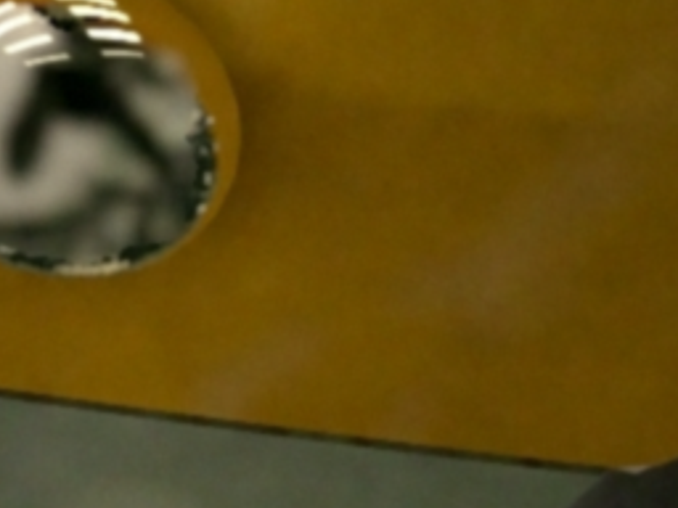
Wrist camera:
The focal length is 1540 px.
Tell me how far into the scene the spot at pixel (75, 117) sits, measured from the camera. Give it in inches. 3.5 inches
How far off is the spot at pixel (578, 178) from whoever took this picture in inches? 4.2 inches
Which is at less depth: the spot at pixel (599, 339) or the spot at pixel (41, 242)? the spot at pixel (41, 242)
What's the camera's distance to the spot at pixel (22, 451) in inches? 5.4 inches
Guess how far the spot at pixel (578, 424) is from the lens. Give it in inches. 5.0 inches
What is the true 3D distance from the spot at pixel (578, 424) to the spot at pixel (22, 451) in inches? 2.0 inches
the spot at pixel (499, 239) further than 3 inches from cam
Return a boolean. true
I want to know how far the spot at pixel (75, 117) is from the spot at pixel (599, 339). Give it in inches. 1.9 inches
